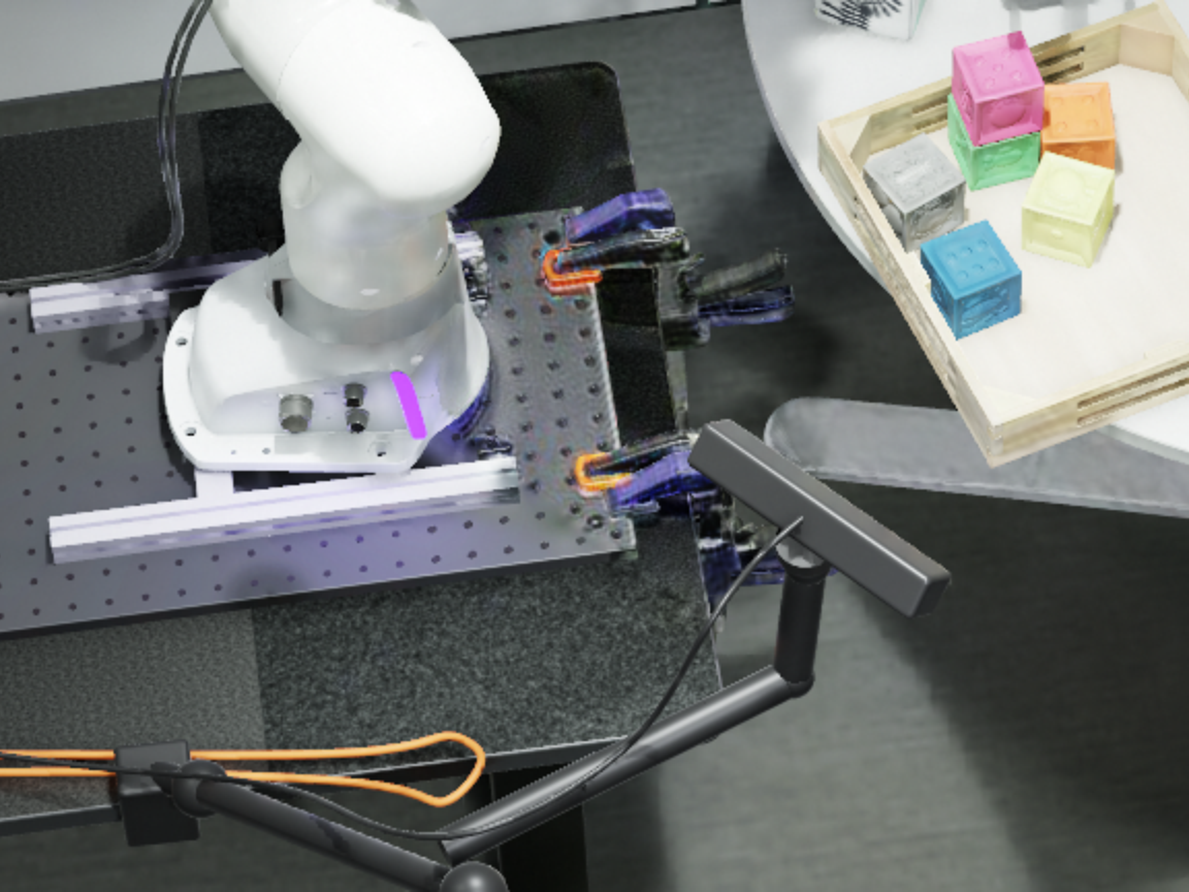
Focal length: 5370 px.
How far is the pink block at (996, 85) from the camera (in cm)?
388.1
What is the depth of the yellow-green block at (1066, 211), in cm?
390.5
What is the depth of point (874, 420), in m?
4.69
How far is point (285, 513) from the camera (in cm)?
371.7
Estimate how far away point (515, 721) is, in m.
3.65
